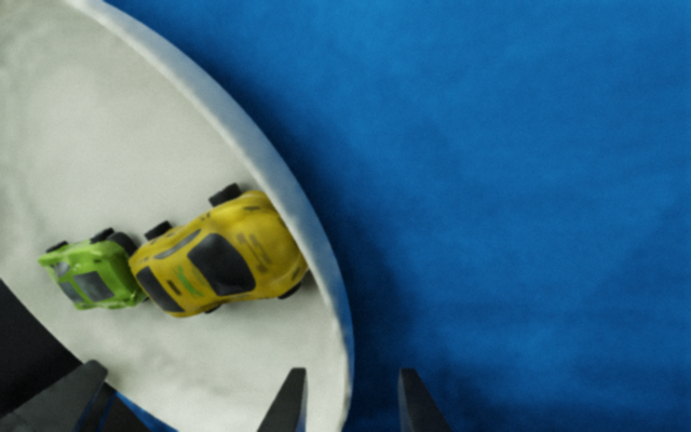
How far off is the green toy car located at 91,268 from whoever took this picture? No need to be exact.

15 cm

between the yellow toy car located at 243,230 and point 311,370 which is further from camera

point 311,370

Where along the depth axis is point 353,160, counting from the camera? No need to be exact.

10 cm

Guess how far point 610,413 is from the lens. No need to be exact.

10 cm

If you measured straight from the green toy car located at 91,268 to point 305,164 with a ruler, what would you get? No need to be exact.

11 cm

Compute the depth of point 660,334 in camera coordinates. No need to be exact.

9 cm

